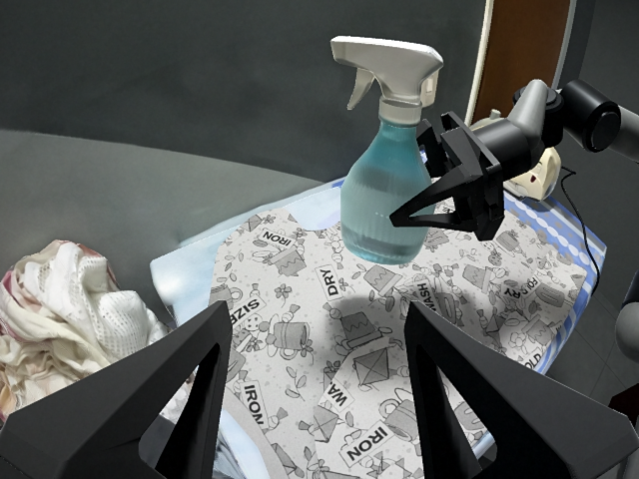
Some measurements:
Need depth of the turquoise spray bottle at pixel (395, 151) from the camera. Report lengths in mm.

231

Distance of the white open knit cloth at pixel (139, 327) from the lens, in mm?

407

Estimate the camera's range to the surface at (257, 228). Report lengths in mm.

499

